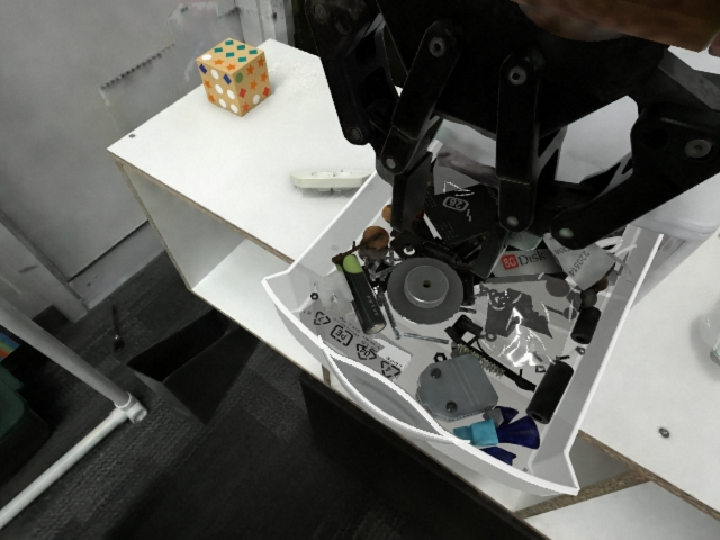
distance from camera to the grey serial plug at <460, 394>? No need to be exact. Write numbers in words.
Twenty-two centimetres.
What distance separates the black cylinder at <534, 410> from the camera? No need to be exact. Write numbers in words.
Twenty-two centimetres.
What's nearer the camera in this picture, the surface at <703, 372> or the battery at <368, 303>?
The battery at <368, 303>.
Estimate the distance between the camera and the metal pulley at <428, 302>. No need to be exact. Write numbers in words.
Twenty-four centimetres.
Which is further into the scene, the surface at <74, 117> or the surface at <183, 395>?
The surface at <74, 117>.
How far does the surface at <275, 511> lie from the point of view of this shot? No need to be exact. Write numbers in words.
Ninety-eight centimetres.
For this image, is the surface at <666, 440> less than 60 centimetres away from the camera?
Yes.
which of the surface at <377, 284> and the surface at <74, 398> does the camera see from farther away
The surface at <74, 398>.
